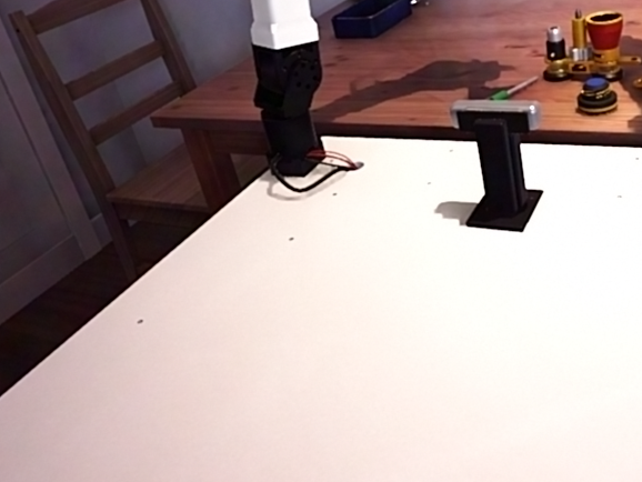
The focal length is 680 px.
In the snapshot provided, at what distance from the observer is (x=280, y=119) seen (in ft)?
2.724

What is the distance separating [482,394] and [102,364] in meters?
0.338

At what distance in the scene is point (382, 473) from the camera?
1.549ft

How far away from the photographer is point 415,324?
0.581 meters

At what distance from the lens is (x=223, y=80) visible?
4.440 ft

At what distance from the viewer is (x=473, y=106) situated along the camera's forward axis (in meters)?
0.645

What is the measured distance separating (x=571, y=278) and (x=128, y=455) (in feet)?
1.223

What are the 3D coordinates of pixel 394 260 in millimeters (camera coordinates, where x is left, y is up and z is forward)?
(-74, -16, 665)

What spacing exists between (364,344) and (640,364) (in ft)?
0.697

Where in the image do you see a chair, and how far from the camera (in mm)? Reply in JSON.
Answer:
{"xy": [177, 177], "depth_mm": 1769}

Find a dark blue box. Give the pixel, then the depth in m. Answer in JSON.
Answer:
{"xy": [353, 19], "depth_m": 1.367}

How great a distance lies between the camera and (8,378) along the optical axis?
2.021 m

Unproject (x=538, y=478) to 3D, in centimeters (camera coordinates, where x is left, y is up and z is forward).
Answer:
(-13.6, -14.4, 43.6)

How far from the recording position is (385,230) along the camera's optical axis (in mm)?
713

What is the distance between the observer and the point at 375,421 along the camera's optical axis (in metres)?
0.509

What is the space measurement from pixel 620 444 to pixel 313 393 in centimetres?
22.3
